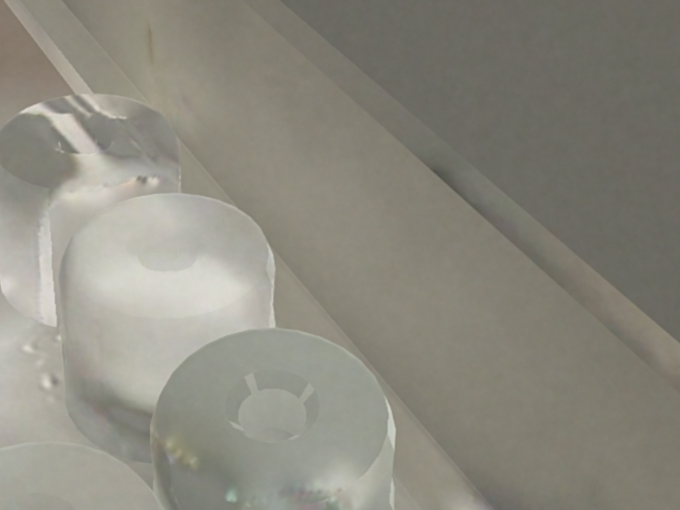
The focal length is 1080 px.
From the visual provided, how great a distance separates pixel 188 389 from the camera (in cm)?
25.4

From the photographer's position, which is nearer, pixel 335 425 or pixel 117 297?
pixel 335 425

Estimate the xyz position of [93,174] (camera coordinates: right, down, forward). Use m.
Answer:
(-0.071, -0.023, 0.312)

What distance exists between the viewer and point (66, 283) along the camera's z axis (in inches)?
11.06

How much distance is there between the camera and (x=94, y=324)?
274 mm

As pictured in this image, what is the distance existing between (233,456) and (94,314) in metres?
0.059

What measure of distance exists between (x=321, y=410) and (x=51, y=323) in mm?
123

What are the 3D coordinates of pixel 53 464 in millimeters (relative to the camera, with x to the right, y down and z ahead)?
(-61, 45, 230)

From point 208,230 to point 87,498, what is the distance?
93mm

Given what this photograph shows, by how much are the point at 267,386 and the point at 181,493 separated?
0.034 m

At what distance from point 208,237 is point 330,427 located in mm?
73

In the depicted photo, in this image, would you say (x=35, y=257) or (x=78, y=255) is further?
(x=35, y=257)

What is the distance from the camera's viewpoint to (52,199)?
0.310 metres

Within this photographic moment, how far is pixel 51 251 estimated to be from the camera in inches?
12.61

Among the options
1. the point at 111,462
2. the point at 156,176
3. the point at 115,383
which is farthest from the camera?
the point at 156,176

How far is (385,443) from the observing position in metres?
0.246

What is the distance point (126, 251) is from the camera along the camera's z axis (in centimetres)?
28.6

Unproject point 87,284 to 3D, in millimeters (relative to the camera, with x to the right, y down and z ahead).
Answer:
(-64, 8, 276)

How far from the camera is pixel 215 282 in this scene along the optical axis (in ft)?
0.912

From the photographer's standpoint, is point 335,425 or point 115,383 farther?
point 115,383

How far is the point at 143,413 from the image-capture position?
0.937 ft

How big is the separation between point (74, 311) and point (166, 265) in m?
0.032

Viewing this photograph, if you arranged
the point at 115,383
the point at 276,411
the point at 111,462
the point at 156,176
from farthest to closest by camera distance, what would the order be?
1. the point at 156,176
2. the point at 115,383
3. the point at 276,411
4. the point at 111,462
